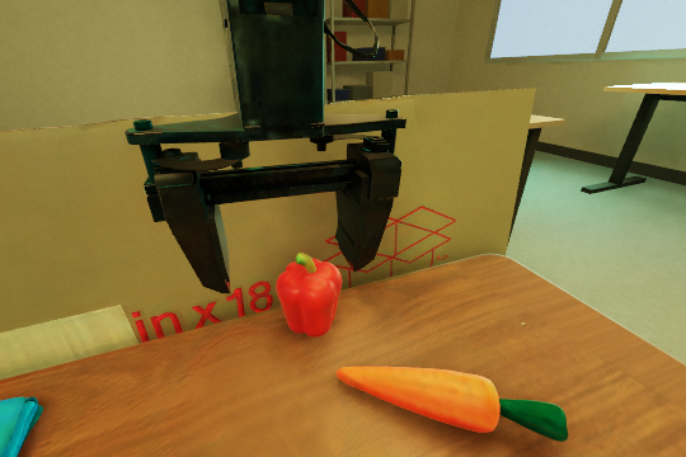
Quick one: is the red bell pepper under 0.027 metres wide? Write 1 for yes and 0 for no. 0
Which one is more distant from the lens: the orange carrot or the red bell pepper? the red bell pepper
